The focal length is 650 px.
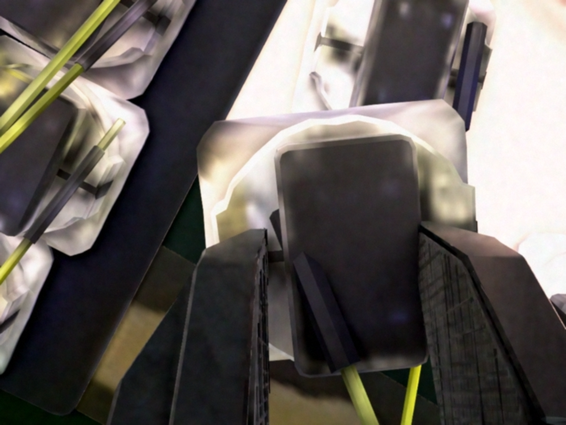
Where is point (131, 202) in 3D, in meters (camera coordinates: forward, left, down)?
(0.191, 0.044, -0.003)

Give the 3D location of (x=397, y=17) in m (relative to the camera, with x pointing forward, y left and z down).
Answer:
(0.161, -0.028, -0.048)

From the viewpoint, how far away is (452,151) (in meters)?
0.12

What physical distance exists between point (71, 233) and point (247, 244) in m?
0.11

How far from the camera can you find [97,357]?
0.20 m

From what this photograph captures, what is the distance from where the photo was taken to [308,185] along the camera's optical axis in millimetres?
101

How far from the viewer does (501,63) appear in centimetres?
19.0

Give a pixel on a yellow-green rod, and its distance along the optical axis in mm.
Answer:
[24,99], 122 mm

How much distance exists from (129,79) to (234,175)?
7.4cm

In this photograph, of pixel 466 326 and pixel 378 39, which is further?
pixel 378 39

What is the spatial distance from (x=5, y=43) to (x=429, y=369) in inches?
6.23

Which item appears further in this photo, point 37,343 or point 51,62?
point 37,343

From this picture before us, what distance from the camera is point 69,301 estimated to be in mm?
196

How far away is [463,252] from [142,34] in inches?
4.58

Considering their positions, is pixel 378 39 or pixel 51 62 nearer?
pixel 51 62

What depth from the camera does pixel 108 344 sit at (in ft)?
0.66

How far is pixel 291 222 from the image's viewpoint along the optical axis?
0.10 metres

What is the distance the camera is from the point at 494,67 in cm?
19.0
